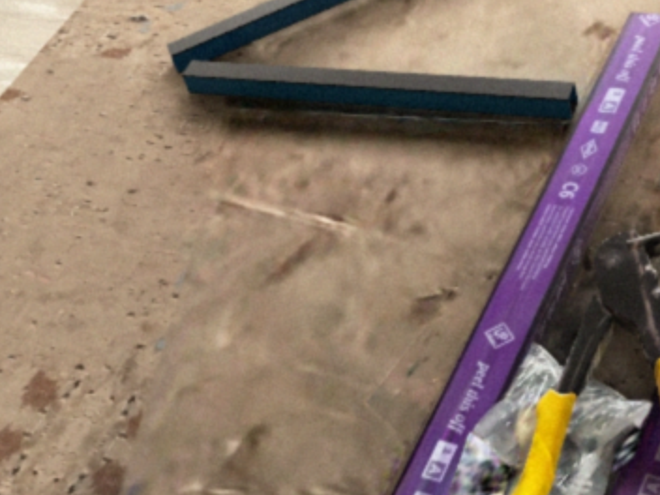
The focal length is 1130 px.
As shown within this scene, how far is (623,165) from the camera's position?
41.04 inches

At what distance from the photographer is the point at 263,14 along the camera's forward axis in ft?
4.317

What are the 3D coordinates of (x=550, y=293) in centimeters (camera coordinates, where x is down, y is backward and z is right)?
(3.8, -93.2, 18.2)

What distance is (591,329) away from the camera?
34.86 inches

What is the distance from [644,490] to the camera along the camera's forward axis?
2.589 ft

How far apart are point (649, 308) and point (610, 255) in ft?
0.223

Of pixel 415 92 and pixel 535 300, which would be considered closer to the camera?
pixel 535 300

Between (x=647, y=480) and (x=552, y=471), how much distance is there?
67 mm

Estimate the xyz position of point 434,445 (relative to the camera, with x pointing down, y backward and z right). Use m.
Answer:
(0.152, -0.862, 0.080)

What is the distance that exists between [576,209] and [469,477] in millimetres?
280

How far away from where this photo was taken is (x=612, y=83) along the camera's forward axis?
108.4 centimetres

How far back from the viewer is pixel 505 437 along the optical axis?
84.3cm

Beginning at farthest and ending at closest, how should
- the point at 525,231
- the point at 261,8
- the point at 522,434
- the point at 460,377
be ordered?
the point at 261,8, the point at 525,231, the point at 460,377, the point at 522,434

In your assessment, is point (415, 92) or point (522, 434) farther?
point (415, 92)

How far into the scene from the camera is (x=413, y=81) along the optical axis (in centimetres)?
116.4

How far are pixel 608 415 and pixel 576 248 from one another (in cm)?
18.4

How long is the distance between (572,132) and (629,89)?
0.243ft

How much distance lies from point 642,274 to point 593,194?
0.120 m

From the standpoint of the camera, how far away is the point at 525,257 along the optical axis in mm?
965

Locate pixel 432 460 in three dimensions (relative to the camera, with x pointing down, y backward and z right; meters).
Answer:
(0.162, -0.853, 0.078)

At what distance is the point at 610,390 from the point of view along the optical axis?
862 mm

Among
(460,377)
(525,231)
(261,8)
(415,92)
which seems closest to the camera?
(460,377)

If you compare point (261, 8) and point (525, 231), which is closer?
point (525, 231)
